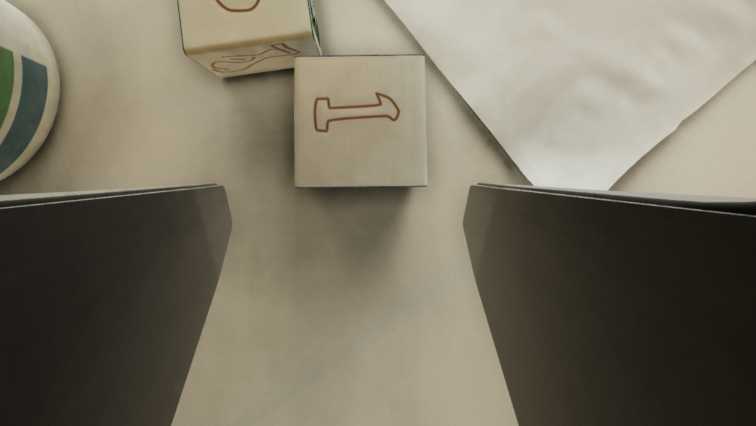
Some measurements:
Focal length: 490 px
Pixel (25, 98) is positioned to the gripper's left.
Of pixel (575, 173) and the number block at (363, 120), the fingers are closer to the number block at (363, 120).
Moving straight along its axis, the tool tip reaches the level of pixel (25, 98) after 34 millimeters.
